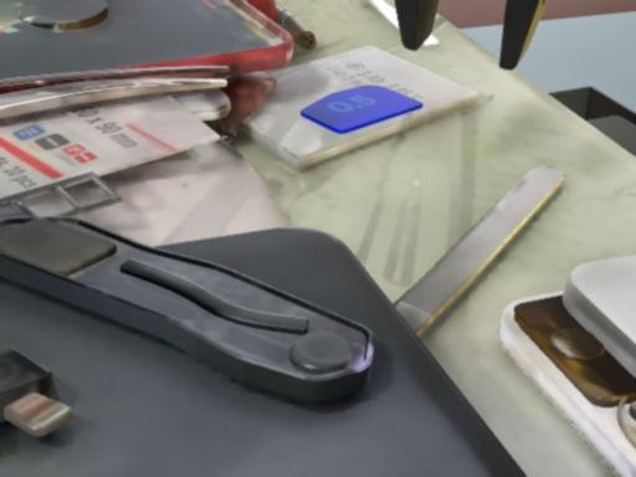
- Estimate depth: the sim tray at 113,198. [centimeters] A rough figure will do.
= 24
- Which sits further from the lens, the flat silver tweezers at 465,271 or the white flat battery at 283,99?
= white flat battery
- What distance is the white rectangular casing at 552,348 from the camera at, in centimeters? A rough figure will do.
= 22
